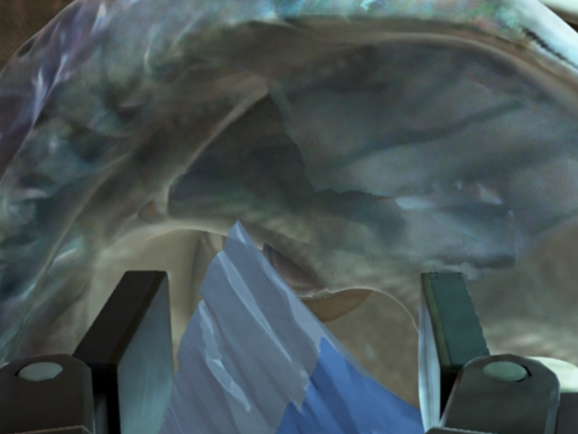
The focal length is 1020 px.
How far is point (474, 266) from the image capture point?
315mm

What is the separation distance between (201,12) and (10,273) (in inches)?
3.32

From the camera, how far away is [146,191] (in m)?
0.314

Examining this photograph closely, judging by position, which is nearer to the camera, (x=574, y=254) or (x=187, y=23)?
(x=187, y=23)

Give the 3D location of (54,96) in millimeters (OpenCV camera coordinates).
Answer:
(-60, -31, 266)

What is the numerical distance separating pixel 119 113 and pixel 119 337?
137 mm

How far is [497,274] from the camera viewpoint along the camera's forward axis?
31.3 centimetres

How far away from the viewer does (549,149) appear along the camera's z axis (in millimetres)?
303

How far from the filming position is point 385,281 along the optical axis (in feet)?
1.078

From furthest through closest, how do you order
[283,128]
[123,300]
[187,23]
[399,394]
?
[399,394]
[283,128]
[187,23]
[123,300]

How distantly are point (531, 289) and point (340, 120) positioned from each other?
0.078 meters

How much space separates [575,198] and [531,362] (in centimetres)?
19.5

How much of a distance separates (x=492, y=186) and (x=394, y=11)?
0.074 meters

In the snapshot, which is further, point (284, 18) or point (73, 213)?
point (73, 213)

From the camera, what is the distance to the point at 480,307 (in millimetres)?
318

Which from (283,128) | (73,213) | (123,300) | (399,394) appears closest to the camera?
(123,300)

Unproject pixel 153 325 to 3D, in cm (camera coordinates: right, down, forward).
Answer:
(-2.0, 1.6, 15.1)

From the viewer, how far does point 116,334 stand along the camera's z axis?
0.450 feet

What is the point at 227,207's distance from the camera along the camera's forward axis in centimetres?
32.0

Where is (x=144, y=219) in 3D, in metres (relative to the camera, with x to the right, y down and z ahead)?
(-0.046, 0.001, 0.328)

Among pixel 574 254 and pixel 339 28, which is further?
pixel 574 254

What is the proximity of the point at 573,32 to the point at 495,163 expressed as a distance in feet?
0.155

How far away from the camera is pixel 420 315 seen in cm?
15.5
